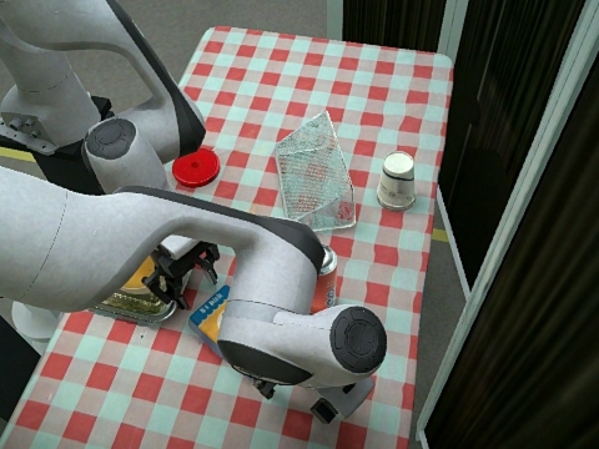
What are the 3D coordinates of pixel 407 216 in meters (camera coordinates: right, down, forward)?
(0.200, -0.015, 1.109)

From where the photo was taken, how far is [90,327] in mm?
1001

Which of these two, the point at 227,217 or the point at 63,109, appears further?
the point at 63,109

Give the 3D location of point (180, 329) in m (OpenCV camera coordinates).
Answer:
(-0.201, 0.178, 0.993)

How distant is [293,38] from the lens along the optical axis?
1422 mm

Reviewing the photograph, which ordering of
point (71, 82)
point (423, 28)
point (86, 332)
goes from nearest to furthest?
point (86, 332), point (71, 82), point (423, 28)

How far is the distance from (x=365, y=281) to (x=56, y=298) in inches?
24.39

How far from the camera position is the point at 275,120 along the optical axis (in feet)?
4.155

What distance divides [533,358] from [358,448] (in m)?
0.282

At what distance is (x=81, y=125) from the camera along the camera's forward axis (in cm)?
121.7

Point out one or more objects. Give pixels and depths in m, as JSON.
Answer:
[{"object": "white wire mesh basket", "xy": [287, 144], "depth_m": 1.154}, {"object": "red round lid", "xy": [209, 162], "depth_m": 1.187}]

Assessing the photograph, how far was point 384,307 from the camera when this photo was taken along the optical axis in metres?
1.003

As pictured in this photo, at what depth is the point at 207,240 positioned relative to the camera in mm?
647

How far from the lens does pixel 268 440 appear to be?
0.883 metres

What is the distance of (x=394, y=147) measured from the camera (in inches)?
47.55

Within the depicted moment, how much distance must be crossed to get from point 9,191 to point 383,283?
0.684 metres

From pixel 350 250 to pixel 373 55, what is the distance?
53.6cm

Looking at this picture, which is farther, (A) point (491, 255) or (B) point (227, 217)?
(A) point (491, 255)
